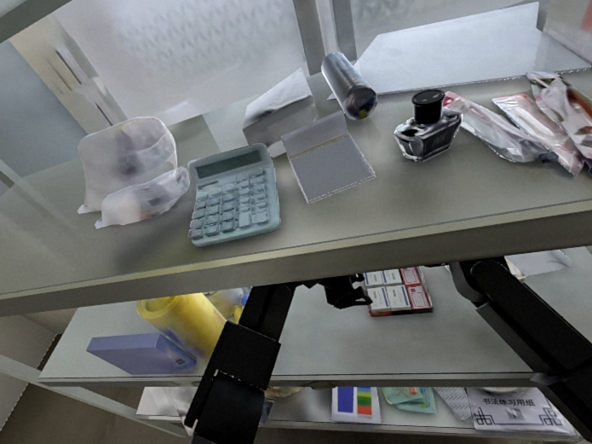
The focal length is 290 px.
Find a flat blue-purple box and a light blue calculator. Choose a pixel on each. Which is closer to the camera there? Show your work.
Flat blue-purple box: pixel (164, 357), depth ≈ 65.2 cm
Light blue calculator: pixel (250, 186), depth ≈ 39.3 cm
Depths: 39.3 < 65.2
Answer: light blue calculator
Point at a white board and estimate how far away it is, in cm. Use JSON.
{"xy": [498, 54], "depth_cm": 41.1}
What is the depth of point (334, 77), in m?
0.475
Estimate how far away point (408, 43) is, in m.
0.549
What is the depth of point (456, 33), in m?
0.503
